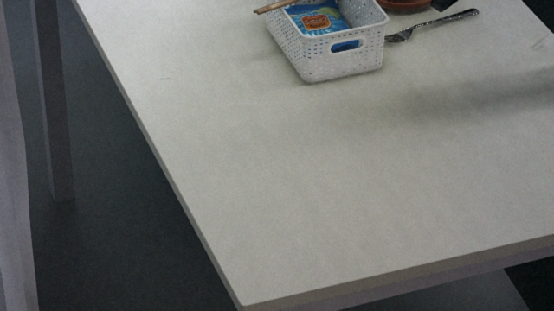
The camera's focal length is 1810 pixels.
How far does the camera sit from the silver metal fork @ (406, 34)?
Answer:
Depth: 293 centimetres.
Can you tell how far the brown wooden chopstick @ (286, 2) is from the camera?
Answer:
About 284 centimetres.
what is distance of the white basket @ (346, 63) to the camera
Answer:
It's about 283 centimetres away.
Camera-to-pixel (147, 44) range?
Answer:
Somewhere near 293 centimetres.
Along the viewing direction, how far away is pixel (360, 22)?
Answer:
Its depth is about 293 centimetres.
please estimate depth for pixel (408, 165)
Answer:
Approximately 264 centimetres.
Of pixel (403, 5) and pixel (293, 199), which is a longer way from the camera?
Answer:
Pixel (403, 5), I'd say.
